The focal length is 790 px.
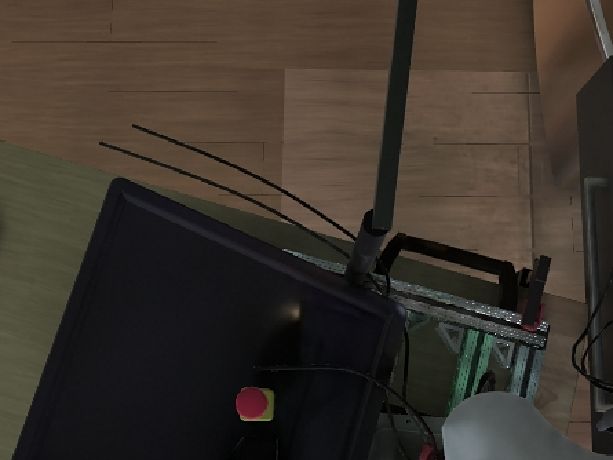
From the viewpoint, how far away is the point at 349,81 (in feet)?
6.717

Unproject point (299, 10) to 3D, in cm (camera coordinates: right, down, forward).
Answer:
(-1.8, -57.9, 208.9)

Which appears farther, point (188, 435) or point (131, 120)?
point (131, 120)

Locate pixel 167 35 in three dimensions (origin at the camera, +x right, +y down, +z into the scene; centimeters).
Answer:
(-36.6, -51.2, 207.8)

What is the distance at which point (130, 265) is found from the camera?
40.83 inches

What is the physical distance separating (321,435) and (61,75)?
1.415 m

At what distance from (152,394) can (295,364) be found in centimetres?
18.8

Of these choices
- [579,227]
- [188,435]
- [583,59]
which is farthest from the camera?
[579,227]

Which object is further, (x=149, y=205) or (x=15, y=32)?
(x=15, y=32)

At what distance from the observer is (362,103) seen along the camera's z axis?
6.676 feet

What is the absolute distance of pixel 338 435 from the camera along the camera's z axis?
0.997 meters

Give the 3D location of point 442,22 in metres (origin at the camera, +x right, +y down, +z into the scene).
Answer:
(0.357, -0.542, 2.079)

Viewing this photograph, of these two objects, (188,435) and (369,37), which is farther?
(369,37)

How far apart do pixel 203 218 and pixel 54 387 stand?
0.936 ft

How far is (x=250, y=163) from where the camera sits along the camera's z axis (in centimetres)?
200.5

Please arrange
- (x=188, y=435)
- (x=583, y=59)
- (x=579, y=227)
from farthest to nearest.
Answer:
(x=579, y=227)
(x=583, y=59)
(x=188, y=435)

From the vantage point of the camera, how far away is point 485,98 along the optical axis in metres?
2.036

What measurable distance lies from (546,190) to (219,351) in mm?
1229

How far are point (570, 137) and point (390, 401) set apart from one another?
899 millimetres

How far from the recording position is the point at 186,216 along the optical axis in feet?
3.380

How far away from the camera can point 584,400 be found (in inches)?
74.00

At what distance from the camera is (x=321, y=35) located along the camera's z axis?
2.074 metres

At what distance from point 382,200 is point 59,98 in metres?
1.465
